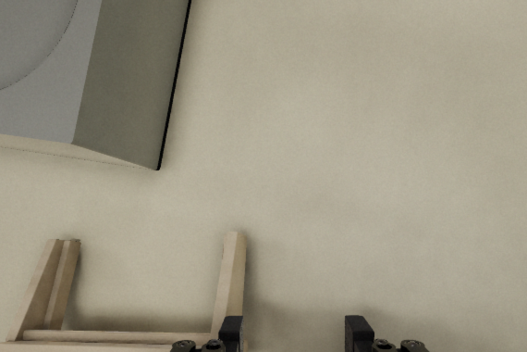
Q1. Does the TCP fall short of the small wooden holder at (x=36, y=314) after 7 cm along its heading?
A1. no

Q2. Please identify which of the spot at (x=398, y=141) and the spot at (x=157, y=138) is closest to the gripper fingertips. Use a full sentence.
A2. Of the spot at (x=398, y=141) and the spot at (x=157, y=138), the one closer to the gripper's fingertips is the spot at (x=398, y=141).

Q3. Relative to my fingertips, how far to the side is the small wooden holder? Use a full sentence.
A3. I need to move sideways to line up with the small wooden holder, and the move is 12.2 cm left.

